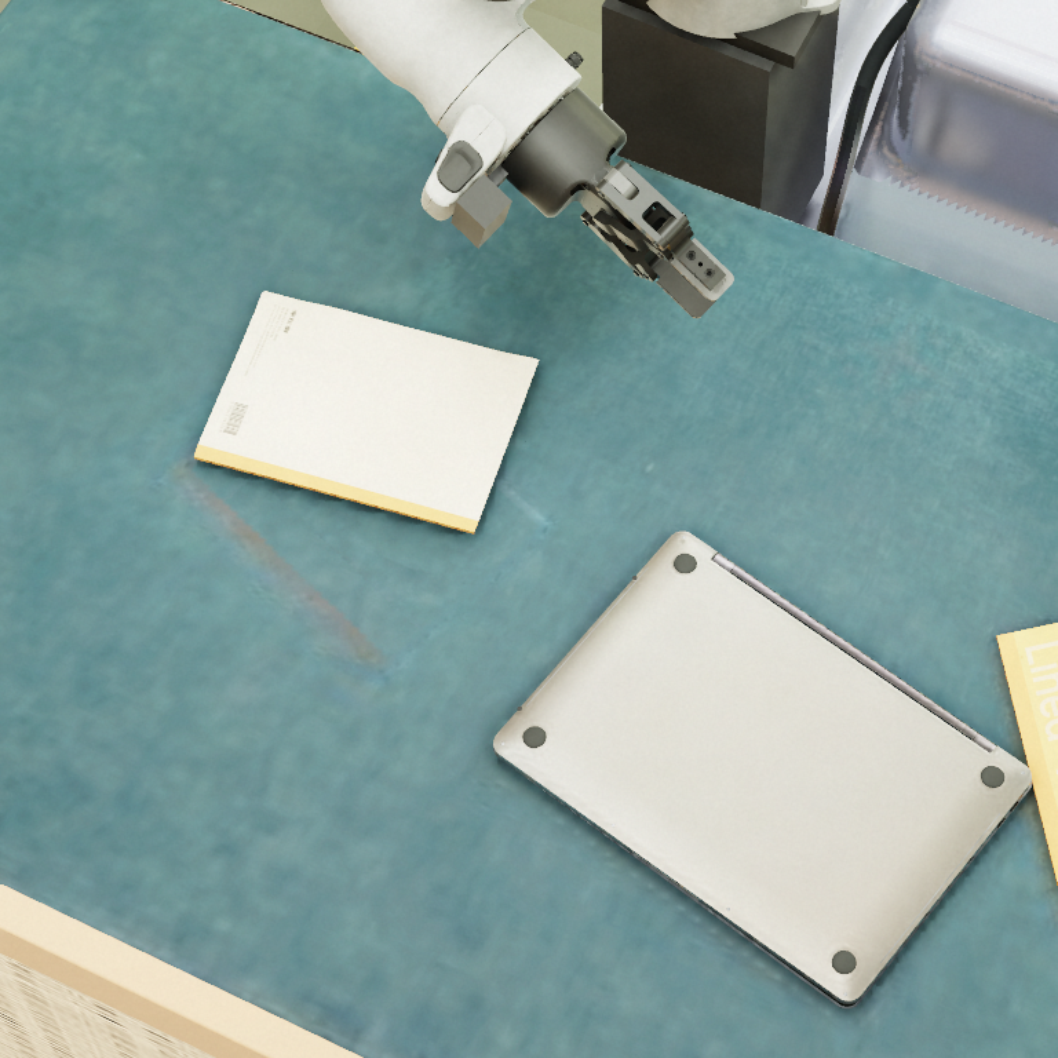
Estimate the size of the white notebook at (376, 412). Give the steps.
True size ≈ 20.8 cm
Opposite edges: (228, 372), (506, 447)
Size in pixels = √((506 − 228)² + (447 − 372)²) = 288 px
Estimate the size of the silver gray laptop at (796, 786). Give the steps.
True size ≈ 30.3 cm
Opposite edges: (585, 632), (945, 895)
Size in pixels = √((945 − 585)² + (895 − 632)²) = 446 px
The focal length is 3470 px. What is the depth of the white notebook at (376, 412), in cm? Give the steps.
Depth = focal length × true size ÷ size in pixels = 3470 × 20.8 ÷ 288 = 250.6 cm
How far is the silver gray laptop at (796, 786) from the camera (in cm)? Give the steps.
Depth = focal length × true size ÷ size in pixels = 3470 × 30.3 ÷ 446 = 235.7 cm
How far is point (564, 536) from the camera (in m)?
2.421
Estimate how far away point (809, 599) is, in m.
2.394
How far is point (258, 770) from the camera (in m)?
2.343
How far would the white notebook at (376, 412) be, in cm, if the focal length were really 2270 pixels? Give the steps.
Depth = focal length × true size ÷ size in pixels = 2270 × 20.8 ÷ 288 = 163.9 cm
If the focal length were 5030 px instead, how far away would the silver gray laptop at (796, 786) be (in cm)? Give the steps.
Depth = focal length × true size ÷ size in pixels = 5030 × 30.3 ÷ 446 = 341.7 cm
